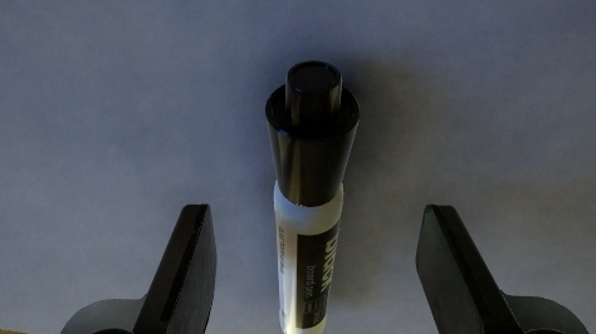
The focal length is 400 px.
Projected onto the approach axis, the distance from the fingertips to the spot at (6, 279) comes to 1.1 in.
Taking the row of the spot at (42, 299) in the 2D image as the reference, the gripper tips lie above it.
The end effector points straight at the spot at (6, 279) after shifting 4.7 in left and 2.0 in down.
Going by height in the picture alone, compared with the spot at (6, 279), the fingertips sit higher.
